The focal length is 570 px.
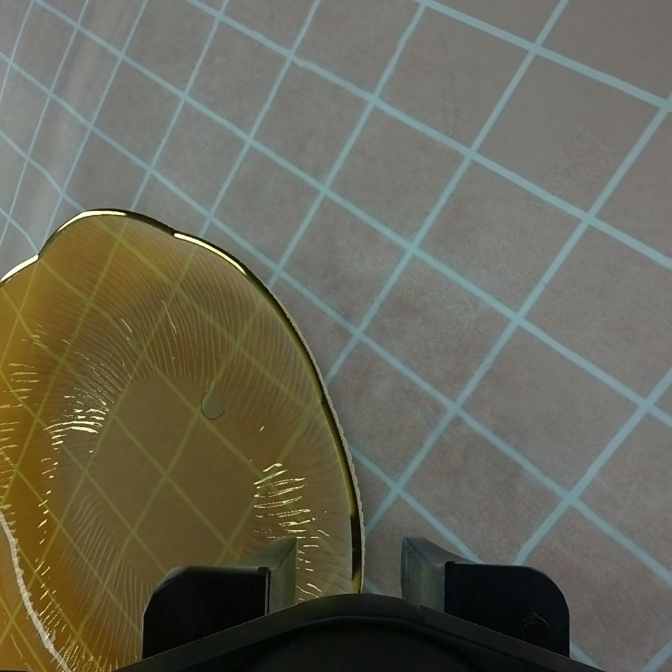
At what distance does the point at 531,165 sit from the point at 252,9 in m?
0.148

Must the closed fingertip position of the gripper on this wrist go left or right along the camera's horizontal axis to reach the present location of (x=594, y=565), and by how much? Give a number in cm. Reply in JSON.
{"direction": "right", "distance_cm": 8.0}

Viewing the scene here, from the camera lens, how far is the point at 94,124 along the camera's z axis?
0.978ft

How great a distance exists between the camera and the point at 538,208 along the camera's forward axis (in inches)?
7.60

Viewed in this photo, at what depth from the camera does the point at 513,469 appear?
0.197 metres

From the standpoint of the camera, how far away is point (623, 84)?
0.591 ft

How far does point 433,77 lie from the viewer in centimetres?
21.1

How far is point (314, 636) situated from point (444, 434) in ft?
0.421

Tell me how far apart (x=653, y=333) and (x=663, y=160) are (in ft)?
0.174

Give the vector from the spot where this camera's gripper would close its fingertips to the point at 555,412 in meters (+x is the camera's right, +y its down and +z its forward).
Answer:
(0.069, -0.048, 0.007)

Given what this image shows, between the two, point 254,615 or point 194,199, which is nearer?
point 254,615

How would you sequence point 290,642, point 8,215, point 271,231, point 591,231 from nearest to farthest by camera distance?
point 290,642
point 591,231
point 271,231
point 8,215

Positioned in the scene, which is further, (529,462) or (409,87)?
(409,87)

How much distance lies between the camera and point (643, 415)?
0.581ft

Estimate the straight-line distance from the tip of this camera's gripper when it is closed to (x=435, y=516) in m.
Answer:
0.044

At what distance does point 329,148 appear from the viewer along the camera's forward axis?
23.4cm

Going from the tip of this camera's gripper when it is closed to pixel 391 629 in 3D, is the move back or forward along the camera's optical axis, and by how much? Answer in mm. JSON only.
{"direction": "back", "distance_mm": 93}

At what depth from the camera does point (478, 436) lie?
0.203 m

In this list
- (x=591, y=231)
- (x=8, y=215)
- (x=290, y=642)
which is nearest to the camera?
(x=290, y=642)

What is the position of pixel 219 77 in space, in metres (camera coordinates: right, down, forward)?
(-0.054, -0.119, 0.263)

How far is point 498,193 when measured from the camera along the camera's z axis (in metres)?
0.200

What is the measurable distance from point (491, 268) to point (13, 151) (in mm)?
296

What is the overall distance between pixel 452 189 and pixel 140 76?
0.579ft

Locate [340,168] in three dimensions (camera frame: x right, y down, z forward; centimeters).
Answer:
(0.2, -6.8, 23.2)

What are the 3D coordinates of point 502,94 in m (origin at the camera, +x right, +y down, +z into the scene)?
(0.058, -0.084, 0.199)

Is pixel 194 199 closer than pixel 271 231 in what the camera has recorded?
No

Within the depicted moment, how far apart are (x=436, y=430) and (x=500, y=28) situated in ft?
0.474
